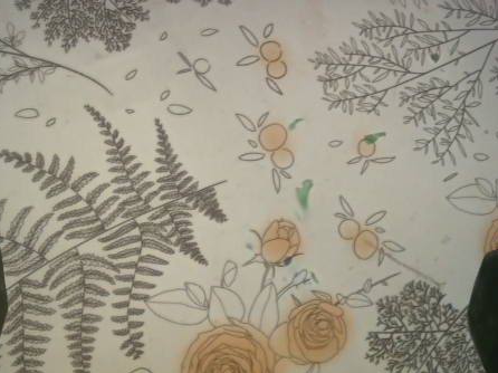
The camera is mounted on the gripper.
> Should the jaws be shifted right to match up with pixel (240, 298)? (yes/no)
yes
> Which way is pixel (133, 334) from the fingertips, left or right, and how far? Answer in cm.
3.2 cm left
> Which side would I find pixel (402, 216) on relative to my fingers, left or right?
right
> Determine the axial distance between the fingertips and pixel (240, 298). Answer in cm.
14.1 cm
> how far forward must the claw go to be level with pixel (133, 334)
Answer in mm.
124 mm
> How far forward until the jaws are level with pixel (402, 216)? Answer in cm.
17.9 cm
